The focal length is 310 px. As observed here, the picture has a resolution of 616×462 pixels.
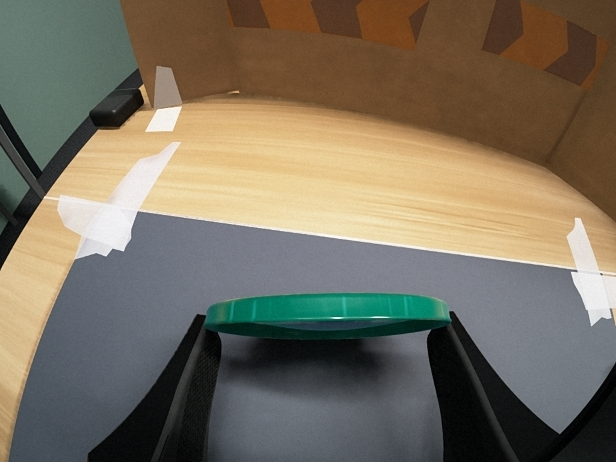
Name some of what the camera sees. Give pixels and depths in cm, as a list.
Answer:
- power brick (118, 99): 26.1 cm
- green round disc (408, 308): 7.2 cm

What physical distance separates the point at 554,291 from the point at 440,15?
0.700ft

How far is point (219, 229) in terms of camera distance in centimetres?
18.8

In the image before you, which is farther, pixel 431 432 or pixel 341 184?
pixel 341 184

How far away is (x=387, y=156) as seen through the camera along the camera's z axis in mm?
231

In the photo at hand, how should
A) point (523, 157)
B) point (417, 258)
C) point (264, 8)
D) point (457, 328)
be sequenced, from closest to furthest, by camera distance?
point (457, 328), point (417, 258), point (264, 8), point (523, 157)

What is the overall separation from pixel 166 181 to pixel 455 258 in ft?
0.697

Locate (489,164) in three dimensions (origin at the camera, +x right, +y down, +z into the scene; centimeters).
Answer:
(15.9, -5.8, 23.1)

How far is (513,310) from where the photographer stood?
15.3 centimetres

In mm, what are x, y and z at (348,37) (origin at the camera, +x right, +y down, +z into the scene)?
(32, -157, 213)

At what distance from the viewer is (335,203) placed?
0.202 m

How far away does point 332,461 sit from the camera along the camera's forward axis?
11.2cm

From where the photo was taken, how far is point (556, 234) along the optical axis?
18.7 centimetres

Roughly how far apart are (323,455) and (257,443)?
3.1 cm

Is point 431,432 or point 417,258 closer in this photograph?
point 431,432

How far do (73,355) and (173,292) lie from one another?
78mm

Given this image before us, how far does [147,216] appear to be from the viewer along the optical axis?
195 mm

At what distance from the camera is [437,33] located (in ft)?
0.610
